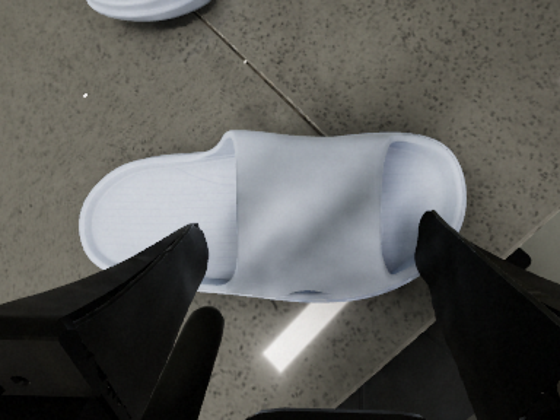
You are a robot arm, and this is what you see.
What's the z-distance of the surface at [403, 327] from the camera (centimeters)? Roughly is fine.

16 cm.

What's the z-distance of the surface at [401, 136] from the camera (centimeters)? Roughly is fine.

14 cm.

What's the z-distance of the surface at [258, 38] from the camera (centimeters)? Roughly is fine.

20 cm.

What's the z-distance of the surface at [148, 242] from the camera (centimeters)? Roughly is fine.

18 cm.

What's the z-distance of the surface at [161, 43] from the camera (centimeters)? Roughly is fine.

21 cm.

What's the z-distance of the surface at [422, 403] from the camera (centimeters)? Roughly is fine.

49 cm.

